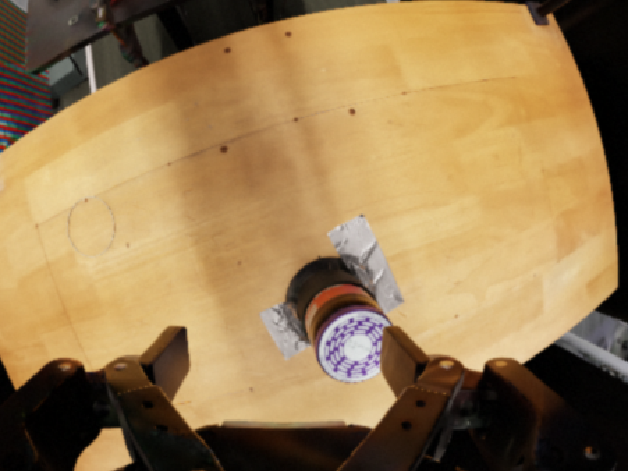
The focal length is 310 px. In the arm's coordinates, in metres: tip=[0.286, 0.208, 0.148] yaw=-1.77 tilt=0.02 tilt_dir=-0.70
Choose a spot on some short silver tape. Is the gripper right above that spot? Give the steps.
Short silver tape: pixel (294, 340)
Going straight down, the gripper lands at: (280, 262)
Error right in the image ≈ 0.018 m
Error up in the image ≈ -0.097 m
Image right, in the arm's axes = (cos(yaw), sin(yaw)) = (cos(-1.77), sin(-1.77)) = (-0.198, -0.980)
Image up, in the arm's axes = (-sin(yaw), cos(yaw)) = (0.980, -0.198)
Move = error right × image right + error up × image up = 0.018 × (-0.198, -0.980) + (-0.097) × (0.980, -0.198) = (-0.099, 0.002) m
Goal = tip + move = (0.286, 0.208) + (-0.099, 0.002) = (0.187, 0.210) m
Distance to move = √((-0.099)² + 0.002²) = 0.099 m
Lined up (within 0.02 m)? 0.099 ≥ 0.02, so no
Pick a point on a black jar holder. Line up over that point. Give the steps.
Black jar holder: pixel (319, 278)
Going straight down, the gripper lands at: (280, 262)
Error right in the image ≈ 0.042 m
Error up in the image ≈ -0.012 m
Image right, in the arm's axes = (cos(yaw), sin(yaw)) = (cos(-1.77), sin(-1.77)) = (-0.198, -0.980)
Image up, in the arm's axes = (-sin(yaw), cos(yaw)) = (0.980, -0.198)
Move = error right × image right + error up × image up = 0.042 × (-0.198, -0.980) + (-0.012) × (0.980, -0.198) = (-0.020, -0.039) m
Goal = tip + move = (0.286, 0.208) + (-0.020, -0.039) = (0.266, 0.169) m
Distance to move = √((-0.020)² + (-0.039)²) = 0.044 m
Lined up before the move (within 0.02 m)? 0.044 ≥ 0.02, so no
